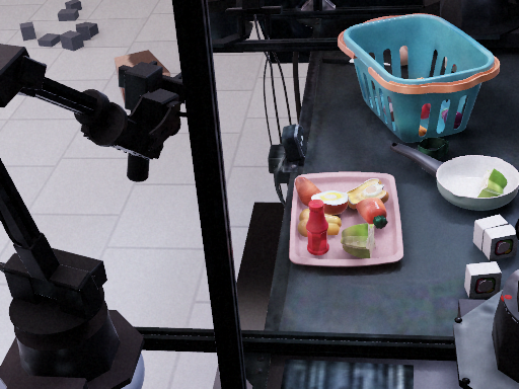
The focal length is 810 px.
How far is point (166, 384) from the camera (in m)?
1.934
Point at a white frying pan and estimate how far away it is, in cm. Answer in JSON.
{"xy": [467, 174], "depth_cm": 120.5}
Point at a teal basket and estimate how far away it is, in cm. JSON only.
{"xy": [372, 33], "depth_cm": 140.5}
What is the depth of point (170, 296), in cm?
220.4
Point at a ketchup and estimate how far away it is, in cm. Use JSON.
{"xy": [315, 232], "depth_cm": 105.0}
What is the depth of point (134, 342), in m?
0.925
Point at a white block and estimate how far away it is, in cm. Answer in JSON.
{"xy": [478, 283], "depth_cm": 97.2}
